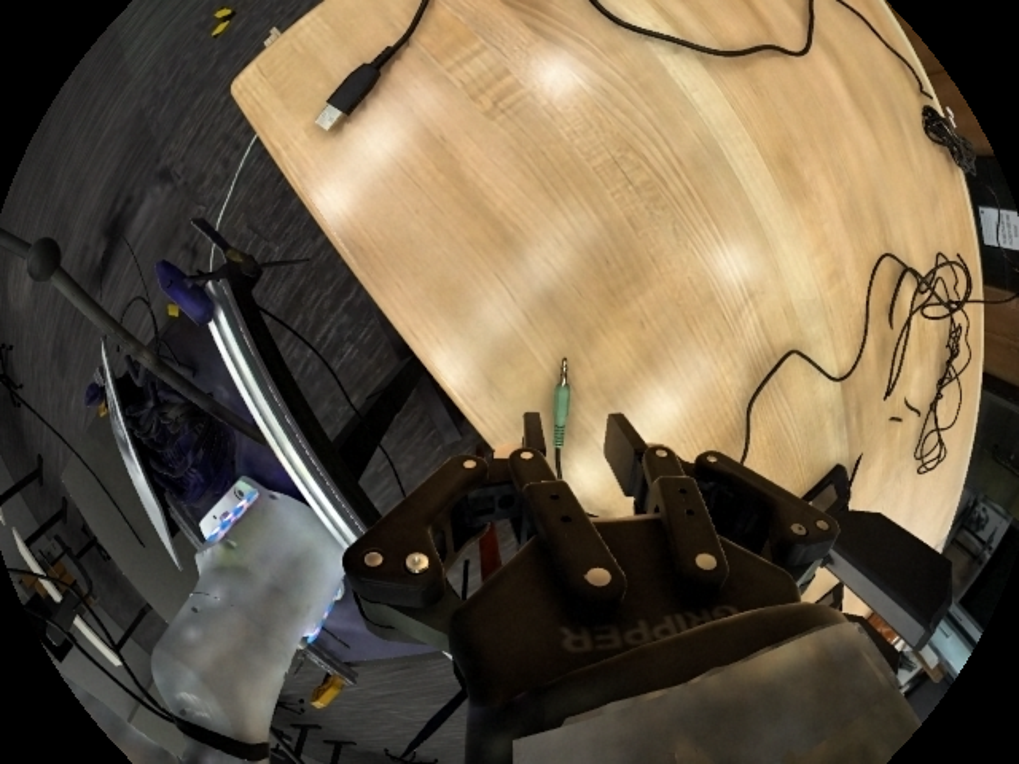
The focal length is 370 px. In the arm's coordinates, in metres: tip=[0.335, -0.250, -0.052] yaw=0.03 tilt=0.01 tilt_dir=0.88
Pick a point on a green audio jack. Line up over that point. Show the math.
Green audio jack: at (559, 430)
Where the gripper would land: (562, 406)
Offset right in the picture ≈ 0.000 m
Offset up in the picture ≈ -0.015 m
Picture right, in the arm's axes = (cos(yaw), sin(yaw)) = (cos(0.03), sin(0.03)) = (1.000, 0.030)
Picture up, in the arm's axes = (-sin(yaw), cos(yaw)) = (-0.030, 1.000)
Move = offset right × picture right + offset up × picture up = 0.000 × (1.000, 0.030) + (-0.015) × (-0.030, 1.000) = (0.000, -0.015) m
New position = tip + move = (0.335, -0.250) + (0.000, -0.015) = (0.335, -0.265) m
Distance to move = √(0.000² + (-0.015)²) = 0.015 m
Lined up before the move (within 0.02 m)? 0.015 < 0.02, so yes
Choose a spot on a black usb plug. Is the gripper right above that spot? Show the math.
Black usb plug: at (368, 78)
Where the gripper would land: (562, 406)
Offset right in the picture ≈ -0.103 m
Offset up in the picture ≈ 0.176 m
Picture right, in the arm's axes = (cos(yaw), sin(yaw)) = (cos(0.03), sin(0.03)) = (1.000, 0.030)
Picture up, in the arm's axes = (-sin(yaw), cos(yaw)) = (-0.030, 1.000)
Move = offset right × picture right + offset up × picture up = -0.103 × (1.000, 0.030) + 0.176 × (-0.030, 1.000) = (-0.108, 0.173) m
New position = tip + move = (0.335, -0.250) + (-0.108, 0.173) = (0.227, -0.077) m
Distance to move = √((-0.108)² + 0.173²) = 0.204 m
Lined up (within 0.02 m)? 0.204 ≥ 0.02, so no
